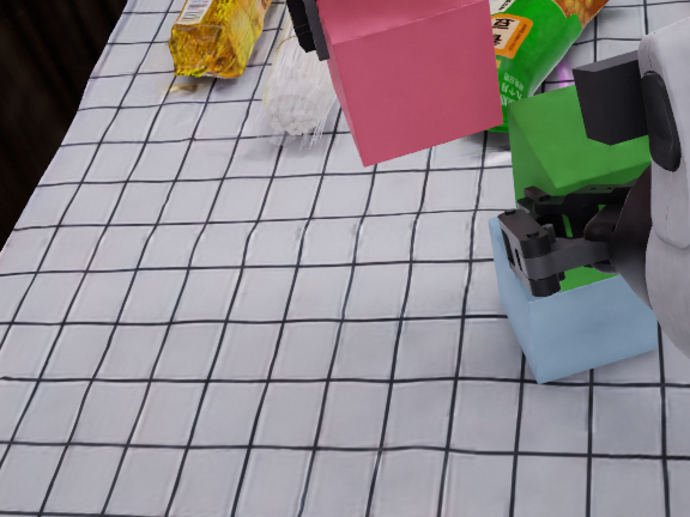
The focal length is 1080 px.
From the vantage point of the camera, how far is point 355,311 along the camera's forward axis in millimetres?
680

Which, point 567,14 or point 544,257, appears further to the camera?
point 567,14

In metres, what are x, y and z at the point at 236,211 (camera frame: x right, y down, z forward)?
(-0.077, -0.034, 0.775)

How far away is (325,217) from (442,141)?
0.806ft

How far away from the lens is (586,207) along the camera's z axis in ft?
1.522

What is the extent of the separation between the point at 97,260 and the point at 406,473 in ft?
0.982

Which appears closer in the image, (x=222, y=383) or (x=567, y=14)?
(x=222, y=383)

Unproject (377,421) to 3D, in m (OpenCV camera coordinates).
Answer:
(0.019, 0.093, 0.615)

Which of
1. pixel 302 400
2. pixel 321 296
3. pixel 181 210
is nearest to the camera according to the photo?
pixel 302 400

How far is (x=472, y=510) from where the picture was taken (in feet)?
1.847

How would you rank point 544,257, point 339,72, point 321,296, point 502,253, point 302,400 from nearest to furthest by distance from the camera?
1. point 544,257
2. point 339,72
3. point 502,253
4. point 302,400
5. point 321,296

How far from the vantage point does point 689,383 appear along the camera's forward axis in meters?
0.591

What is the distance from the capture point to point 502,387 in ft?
2.008

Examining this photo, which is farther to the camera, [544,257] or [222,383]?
[222,383]

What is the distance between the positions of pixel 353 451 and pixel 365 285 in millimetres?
128

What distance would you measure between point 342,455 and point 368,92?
22.0cm

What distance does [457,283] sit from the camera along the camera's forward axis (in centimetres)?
67.9

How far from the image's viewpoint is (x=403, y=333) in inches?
25.85

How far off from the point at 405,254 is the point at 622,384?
17.0cm

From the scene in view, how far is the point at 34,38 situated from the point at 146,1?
288 millimetres

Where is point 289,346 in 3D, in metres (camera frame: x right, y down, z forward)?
(-0.034, 0.054, 0.670)

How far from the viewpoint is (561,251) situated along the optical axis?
0.430 meters

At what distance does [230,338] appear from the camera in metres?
0.686
